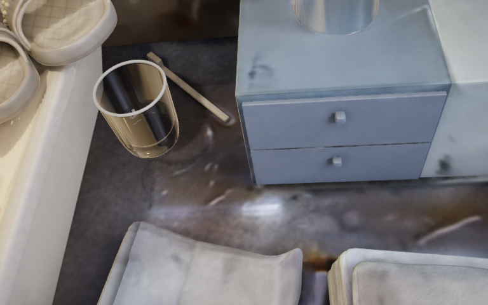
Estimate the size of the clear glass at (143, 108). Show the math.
True size ≈ 10.4 cm
Edge pixels: (114, 65), (170, 148)
Size in the image = √((170 - 114)² + (148 - 65)²) = 100 px
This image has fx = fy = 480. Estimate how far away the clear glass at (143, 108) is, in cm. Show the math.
Distance from the camera = focal length · true size / size in the image = 480 · 10.4 / 100 = 49.9 cm
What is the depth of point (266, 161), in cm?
45.1
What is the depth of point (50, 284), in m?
0.436
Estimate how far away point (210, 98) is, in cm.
57.2
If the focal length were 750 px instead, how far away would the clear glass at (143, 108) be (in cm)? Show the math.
Distance from the camera = focal length · true size / size in the image = 750 · 10.4 / 100 = 78.0 cm
